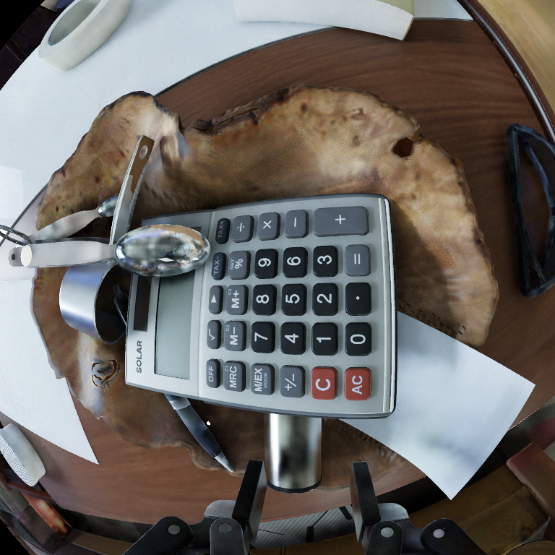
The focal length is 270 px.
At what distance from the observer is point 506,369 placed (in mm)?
89

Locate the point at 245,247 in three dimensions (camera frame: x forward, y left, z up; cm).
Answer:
(13.2, 1.6, 1.5)

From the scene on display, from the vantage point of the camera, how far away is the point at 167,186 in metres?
0.147

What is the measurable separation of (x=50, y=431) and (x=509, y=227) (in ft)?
1.769

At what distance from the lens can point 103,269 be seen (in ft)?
0.422

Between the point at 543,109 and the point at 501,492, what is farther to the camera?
the point at 501,492

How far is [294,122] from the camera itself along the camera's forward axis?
0.119 meters

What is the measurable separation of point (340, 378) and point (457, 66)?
0.253m

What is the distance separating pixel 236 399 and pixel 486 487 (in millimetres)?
742

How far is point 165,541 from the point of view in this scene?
0.056 meters

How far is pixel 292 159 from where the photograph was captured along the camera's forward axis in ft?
0.429

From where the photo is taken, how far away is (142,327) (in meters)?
0.139

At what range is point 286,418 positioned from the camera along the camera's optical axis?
12.0 centimetres

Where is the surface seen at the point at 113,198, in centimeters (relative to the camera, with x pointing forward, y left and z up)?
(13.3, 9.6, 4.5)

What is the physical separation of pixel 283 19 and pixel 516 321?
312mm

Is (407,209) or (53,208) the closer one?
(407,209)
